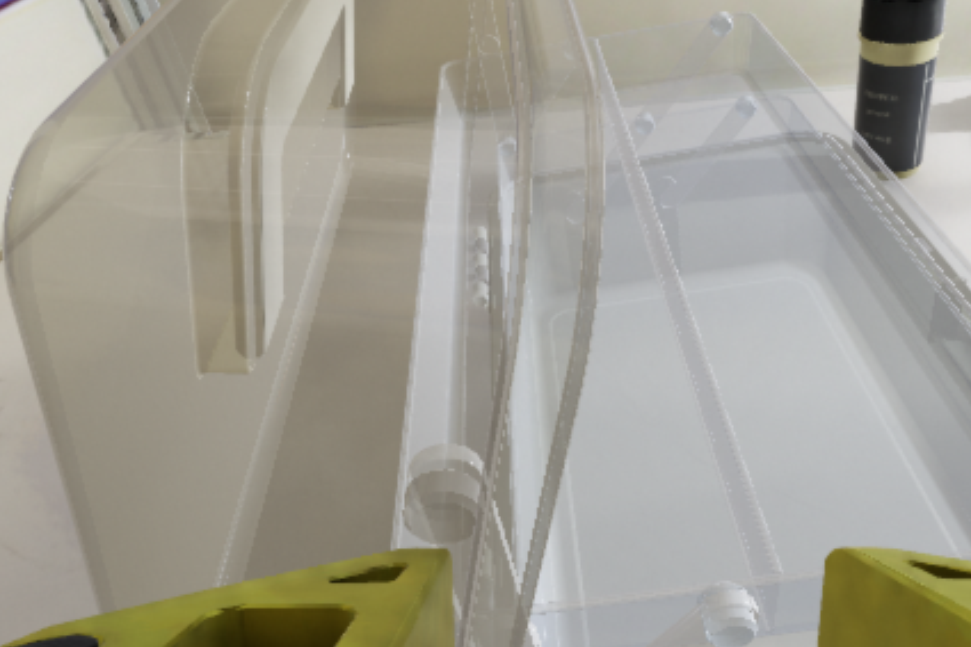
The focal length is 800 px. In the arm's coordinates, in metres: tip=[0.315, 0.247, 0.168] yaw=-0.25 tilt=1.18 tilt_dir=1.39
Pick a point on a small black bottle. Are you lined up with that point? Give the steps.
Small black bottle: at (905, 88)
Where the gripper would land if lowered straight down: below the picture
Gap right in the picture ≈ 0.169 m
Gap up in the picture ≈ 0.326 m
Picture right, in the arm's axes = (cos(yaw), sin(yaw)) = (cos(-0.25), sin(-0.25)) = (0.969, -0.247)
Picture up, in the arm's axes = (-sin(yaw), cos(yaw)) = (0.247, 0.969)
Move = gap right * picture right + gap up * picture up = 0.169 * (0.969, -0.247) + 0.326 * (0.247, 0.969) = (0.244, 0.274) m
Target = tip + move = (0.315, 0.247) + (0.244, 0.274) = (0.559, 0.521) m
Distance to move = sqrt(0.244^2 + 0.274^2) = 0.367 m
Lined up (within 0.02 m)? 0.367 >= 0.02, so no
